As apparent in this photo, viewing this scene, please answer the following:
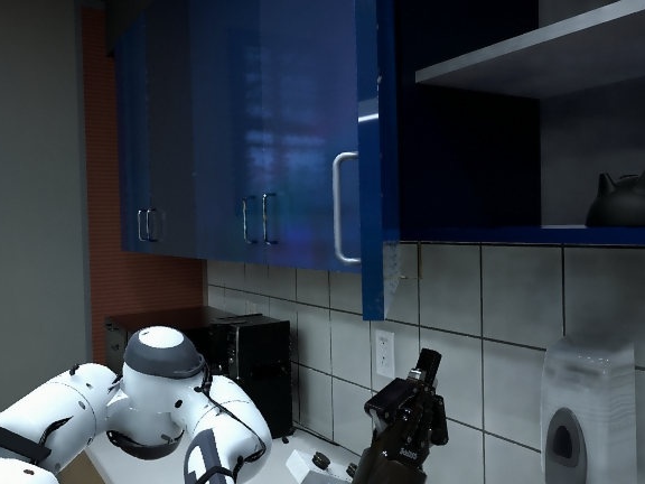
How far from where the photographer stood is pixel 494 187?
3.556 ft

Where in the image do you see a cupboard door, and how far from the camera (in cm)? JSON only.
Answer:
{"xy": [376, 164], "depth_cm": 53.0}

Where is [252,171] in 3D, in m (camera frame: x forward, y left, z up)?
(1.399, 0.161, 0.161)

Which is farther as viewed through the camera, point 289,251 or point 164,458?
point 164,458

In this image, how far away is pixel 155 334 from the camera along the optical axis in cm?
93.4

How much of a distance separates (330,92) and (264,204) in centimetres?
29.5

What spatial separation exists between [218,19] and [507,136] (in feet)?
2.678

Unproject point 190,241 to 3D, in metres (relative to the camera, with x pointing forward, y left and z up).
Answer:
(1.759, 0.380, 0.002)

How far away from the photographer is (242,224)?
1455 millimetres

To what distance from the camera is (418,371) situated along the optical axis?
26.64 inches

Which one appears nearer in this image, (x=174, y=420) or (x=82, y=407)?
(x=82, y=407)

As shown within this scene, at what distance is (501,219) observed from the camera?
3.589 feet

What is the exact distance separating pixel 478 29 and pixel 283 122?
0.420 m

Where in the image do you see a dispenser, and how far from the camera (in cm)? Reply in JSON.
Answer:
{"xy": [572, 471], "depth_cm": 100.6}

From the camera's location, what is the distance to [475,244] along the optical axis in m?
1.319

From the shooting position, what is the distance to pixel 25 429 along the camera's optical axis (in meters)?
0.777

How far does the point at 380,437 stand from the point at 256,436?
0.851ft

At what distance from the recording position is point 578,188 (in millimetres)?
1083

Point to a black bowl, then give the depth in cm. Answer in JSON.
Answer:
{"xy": [632, 208], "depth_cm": 67.4}
